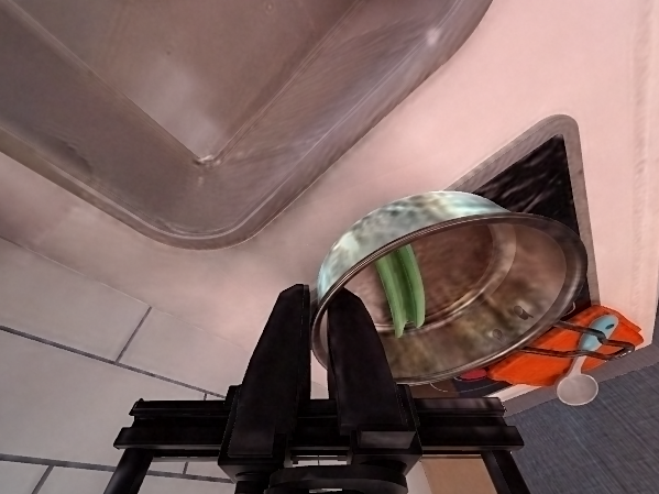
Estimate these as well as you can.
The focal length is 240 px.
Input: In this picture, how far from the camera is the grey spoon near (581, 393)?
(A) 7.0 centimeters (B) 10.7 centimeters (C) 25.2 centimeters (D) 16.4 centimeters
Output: C
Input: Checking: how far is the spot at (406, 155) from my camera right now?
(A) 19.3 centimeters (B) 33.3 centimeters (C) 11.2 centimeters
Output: C
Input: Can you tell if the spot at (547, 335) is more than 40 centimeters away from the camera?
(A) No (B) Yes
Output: A
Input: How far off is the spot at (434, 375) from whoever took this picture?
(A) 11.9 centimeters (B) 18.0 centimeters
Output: A
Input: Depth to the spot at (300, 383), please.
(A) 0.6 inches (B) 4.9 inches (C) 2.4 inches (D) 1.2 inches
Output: C
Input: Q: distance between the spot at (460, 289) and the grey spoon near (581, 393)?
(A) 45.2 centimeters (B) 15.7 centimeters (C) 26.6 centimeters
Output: C
